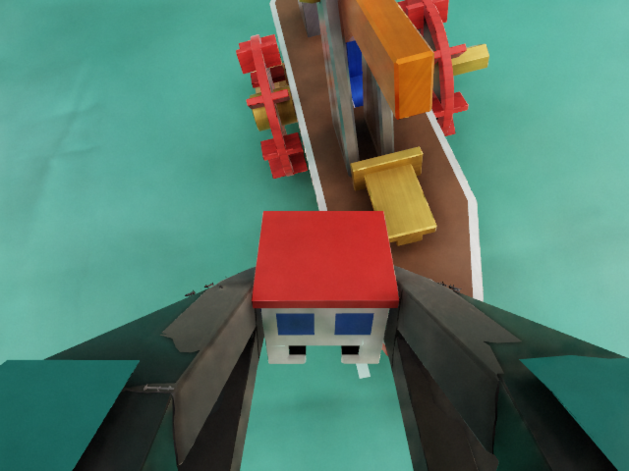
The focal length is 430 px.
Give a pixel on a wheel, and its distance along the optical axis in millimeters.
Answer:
(254,56), 184 millimeters

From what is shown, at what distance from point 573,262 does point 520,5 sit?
19.4 cm

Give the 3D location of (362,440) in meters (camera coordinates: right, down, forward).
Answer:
(0.019, 0.080, 0.168)

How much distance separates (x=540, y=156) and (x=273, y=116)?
0.141m

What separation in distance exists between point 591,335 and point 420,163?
0.101 m

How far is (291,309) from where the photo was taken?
0.330 feet

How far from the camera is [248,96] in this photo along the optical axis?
0.283 m

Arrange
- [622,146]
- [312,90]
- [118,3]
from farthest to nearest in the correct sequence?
[118,3], [622,146], [312,90]

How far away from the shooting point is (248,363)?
99 mm

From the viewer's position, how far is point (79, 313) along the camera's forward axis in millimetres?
217

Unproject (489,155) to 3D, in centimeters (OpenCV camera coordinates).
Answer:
(9.3, -4.3, 23.0)

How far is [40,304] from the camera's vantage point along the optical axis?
22.3cm

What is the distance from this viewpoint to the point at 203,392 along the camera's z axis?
2.41 inches

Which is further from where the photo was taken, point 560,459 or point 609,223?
point 609,223

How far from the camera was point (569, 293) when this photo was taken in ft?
0.610

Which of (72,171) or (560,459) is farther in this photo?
(72,171)

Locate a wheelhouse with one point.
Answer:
(316, 276)

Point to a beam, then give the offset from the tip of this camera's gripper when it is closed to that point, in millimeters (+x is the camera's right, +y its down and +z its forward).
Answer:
(378, 32), offset (11, -53, -37)

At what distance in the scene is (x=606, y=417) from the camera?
43 millimetres

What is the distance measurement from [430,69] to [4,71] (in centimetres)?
38.5
